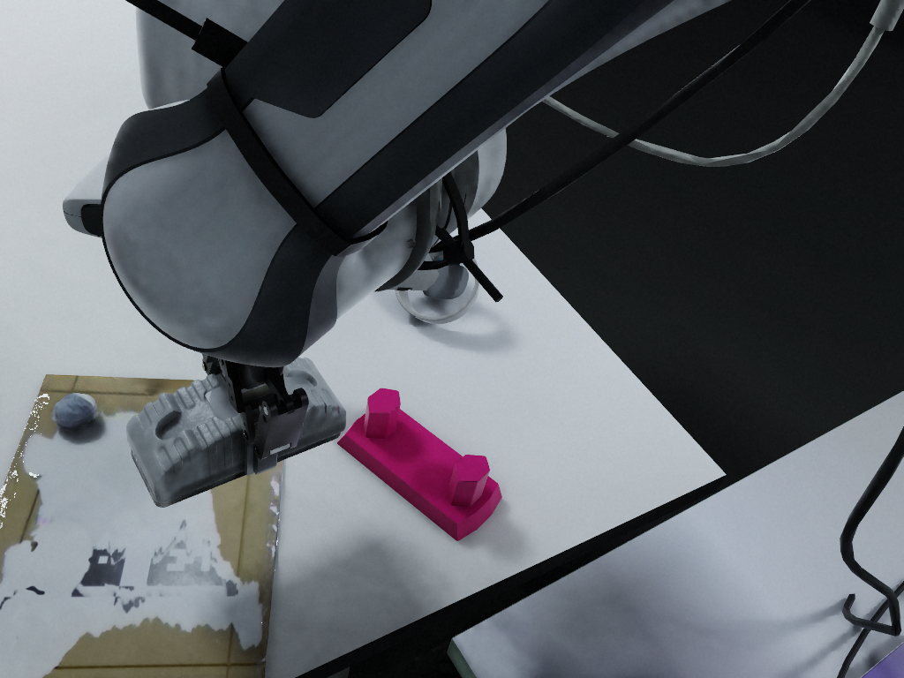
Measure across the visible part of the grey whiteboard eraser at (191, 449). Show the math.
Physical span: about 7.1 cm
Edge pixels: (169, 393), (208, 490)
Span in the image = sqrt((208 - 169)^2 + (490 - 393)^2) = 105 px
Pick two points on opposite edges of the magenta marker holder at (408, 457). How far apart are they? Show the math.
Physical span: about 13.7 cm
Edge pixels: (365, 412), (491, 515)
Span in the image = sqrt((491 - 365)^2 + (515 - 412)^2) = 163 px
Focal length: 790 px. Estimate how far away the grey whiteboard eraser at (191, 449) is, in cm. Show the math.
Depth = focal length * physical span / span in the image = 790 * 7.1 / 105 = 53.4 cm
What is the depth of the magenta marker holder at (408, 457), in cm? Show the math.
Depth = focal length * physical span / span in the image = 790 * 13.7 / 163 = 66.4 cm
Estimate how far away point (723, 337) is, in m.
2.08
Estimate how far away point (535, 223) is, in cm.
231.5
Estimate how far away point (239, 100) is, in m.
0.23
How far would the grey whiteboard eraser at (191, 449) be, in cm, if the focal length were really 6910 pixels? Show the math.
Depth = focal length * physical span / span in the image = 6910 * 7.1 / 105 = 467.2 cm
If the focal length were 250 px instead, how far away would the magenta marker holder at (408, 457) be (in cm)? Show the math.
Depth = focal length * physical span / span in the image = 250 * 13.7 / 163 = 21.0 cm
